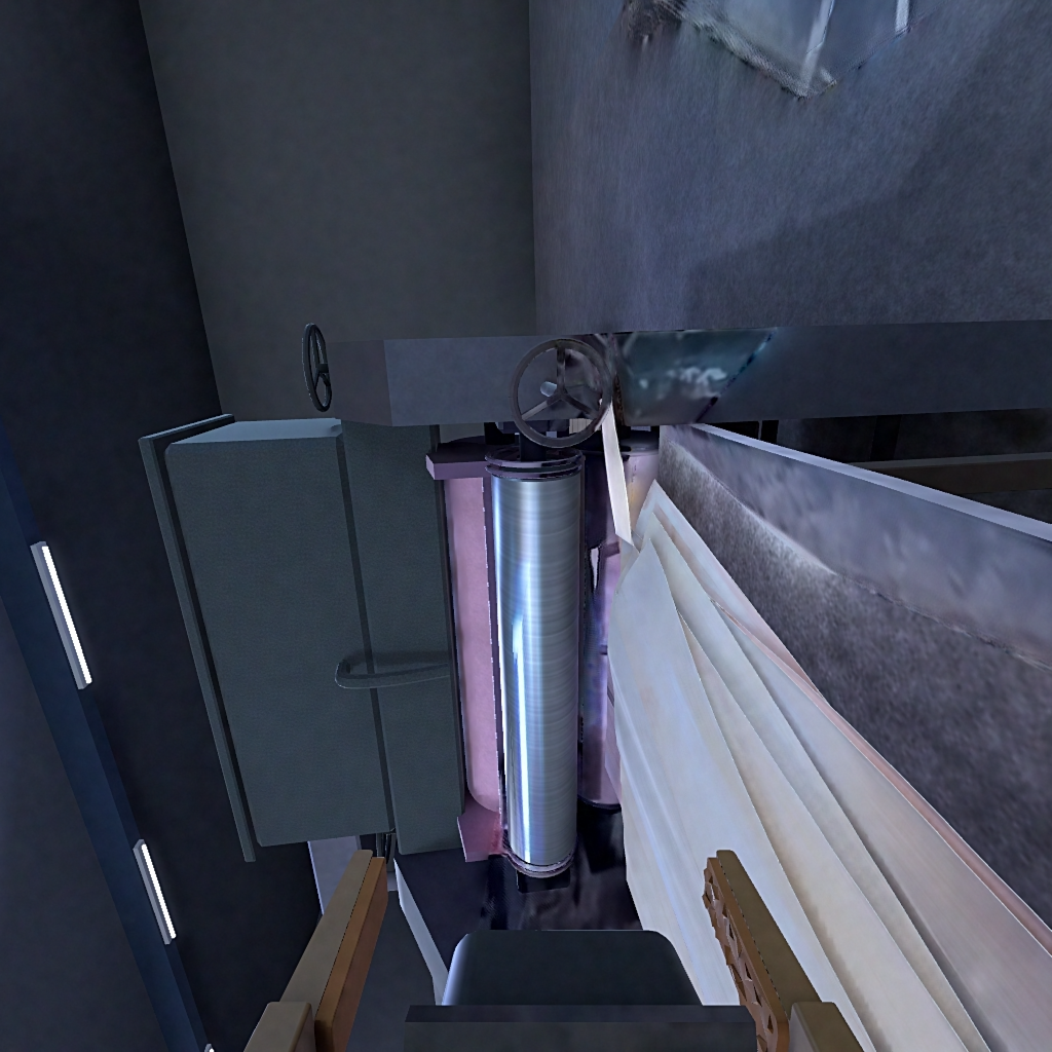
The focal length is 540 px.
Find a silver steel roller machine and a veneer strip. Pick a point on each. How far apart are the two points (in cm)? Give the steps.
Silver steel roller machine: pixel (537, 826), depth ≈ 140.8 cm
Veneer strip: pixel (624, 519), depth ≈ 101.2 cm
Difference in the image plane ≈ 81.4 cm
Depth difference = 140.8 - 101.2 = 39.6 cm
Total distance = √(difference in the image plane² + depth difference²) = √(81.4² + 39.6²) = 90.5 cm
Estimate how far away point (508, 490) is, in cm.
111.6
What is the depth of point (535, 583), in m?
1.167
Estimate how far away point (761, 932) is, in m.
0.103
